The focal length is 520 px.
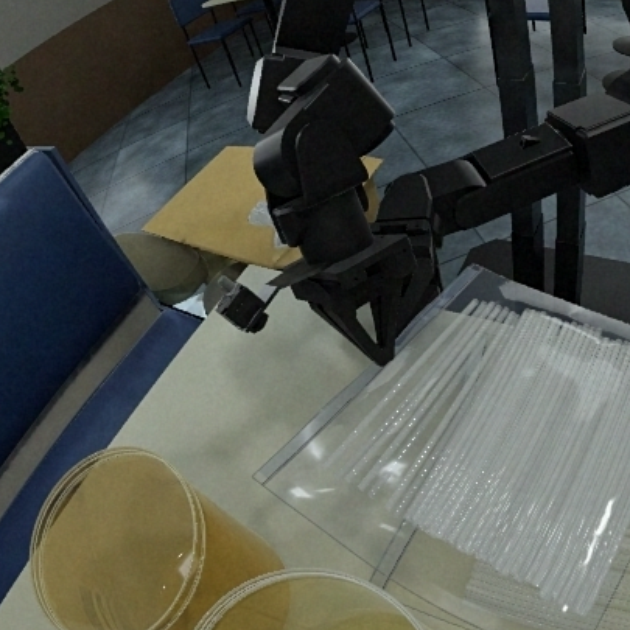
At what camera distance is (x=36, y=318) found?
38.62 inches

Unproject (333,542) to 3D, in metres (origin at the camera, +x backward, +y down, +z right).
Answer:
(-0.425, 0.199, 0.013)

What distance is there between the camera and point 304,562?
1.381 feet

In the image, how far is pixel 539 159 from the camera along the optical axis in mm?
491

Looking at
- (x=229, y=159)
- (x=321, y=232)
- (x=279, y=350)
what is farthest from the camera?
(x=229, y=159)

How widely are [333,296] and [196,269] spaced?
981 mm

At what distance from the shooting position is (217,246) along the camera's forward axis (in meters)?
1.28

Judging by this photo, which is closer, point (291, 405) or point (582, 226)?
point (291, 405)

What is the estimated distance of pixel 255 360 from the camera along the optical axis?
0.59 meters

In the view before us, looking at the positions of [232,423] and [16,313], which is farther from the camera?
[16,313]

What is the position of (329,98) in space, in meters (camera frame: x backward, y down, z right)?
(-0.349, -0.154, 0.008)

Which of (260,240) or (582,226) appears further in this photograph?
(260,240)

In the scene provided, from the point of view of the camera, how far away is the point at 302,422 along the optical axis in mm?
519

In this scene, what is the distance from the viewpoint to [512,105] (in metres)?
0.77

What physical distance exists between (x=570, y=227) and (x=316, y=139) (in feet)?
2.42

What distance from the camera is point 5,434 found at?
0.95 m

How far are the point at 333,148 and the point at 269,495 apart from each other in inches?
12.61

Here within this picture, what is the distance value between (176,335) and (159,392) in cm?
53.7

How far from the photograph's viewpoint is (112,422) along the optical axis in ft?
3.35

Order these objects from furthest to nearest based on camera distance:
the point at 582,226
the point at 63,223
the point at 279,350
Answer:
the point at 63,223, the point at 582,226, the point at 279,350

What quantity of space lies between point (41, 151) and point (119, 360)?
20.50 inches

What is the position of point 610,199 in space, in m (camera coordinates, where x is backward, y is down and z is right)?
(-1.759, -0.443, 1.152)

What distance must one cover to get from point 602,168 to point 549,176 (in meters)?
0.06
